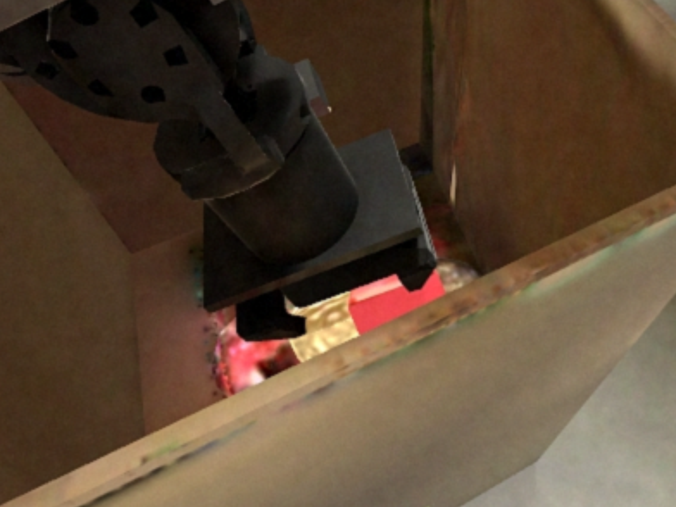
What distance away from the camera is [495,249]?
404 millimetres

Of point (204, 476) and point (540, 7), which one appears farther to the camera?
point (540, 7)

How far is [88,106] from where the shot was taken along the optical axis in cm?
17.9

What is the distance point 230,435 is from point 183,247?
387mm

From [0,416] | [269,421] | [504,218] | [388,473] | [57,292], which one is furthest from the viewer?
[504,218]

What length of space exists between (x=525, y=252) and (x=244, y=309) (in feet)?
0.580

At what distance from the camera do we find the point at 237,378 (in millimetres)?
416

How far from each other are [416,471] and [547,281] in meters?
0.148

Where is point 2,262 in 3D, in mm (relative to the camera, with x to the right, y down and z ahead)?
(-157, 4, 290)

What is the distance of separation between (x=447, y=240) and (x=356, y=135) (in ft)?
0.397

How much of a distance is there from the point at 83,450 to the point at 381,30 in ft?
1.075

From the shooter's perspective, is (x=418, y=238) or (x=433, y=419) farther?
(x=418, y=238)

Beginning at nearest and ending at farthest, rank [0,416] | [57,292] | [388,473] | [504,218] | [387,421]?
[387,421], [388,473], [0,416], [57,292], [504,218]

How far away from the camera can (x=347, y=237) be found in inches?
9.86

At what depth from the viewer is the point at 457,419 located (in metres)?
0.215

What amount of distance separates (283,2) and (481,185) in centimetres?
18.0

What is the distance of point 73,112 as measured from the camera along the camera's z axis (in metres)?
0.374

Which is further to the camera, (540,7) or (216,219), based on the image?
(216,219)

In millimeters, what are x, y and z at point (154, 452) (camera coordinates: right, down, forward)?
(-36, 39, 120)

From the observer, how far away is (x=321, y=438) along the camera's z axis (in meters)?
0.158

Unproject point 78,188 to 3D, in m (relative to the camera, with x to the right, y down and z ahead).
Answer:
(-0.178, -0.046, 0.417)

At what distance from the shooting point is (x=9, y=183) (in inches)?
12.54

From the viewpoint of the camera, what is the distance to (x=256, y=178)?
0.197m
